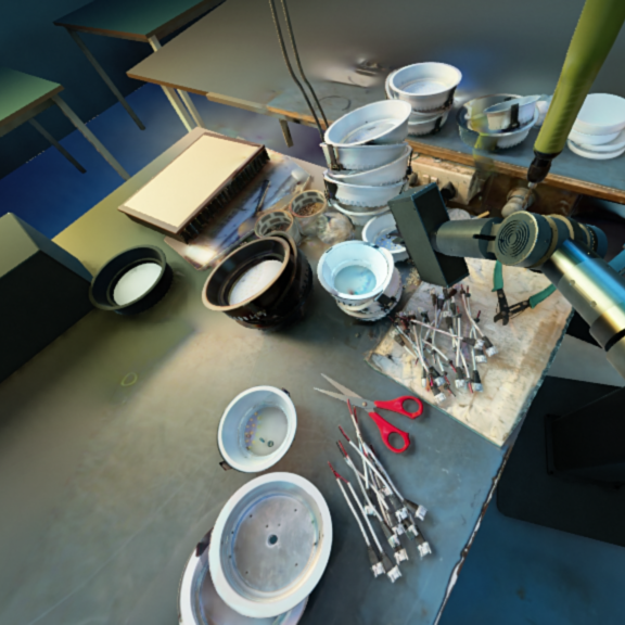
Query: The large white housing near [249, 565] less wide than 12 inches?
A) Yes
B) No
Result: A
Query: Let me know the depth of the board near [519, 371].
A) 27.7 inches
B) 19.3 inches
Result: B
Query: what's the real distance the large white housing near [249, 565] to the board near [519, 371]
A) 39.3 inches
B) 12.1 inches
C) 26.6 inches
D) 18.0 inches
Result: D
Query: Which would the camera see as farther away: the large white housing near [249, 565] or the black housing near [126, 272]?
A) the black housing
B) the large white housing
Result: A
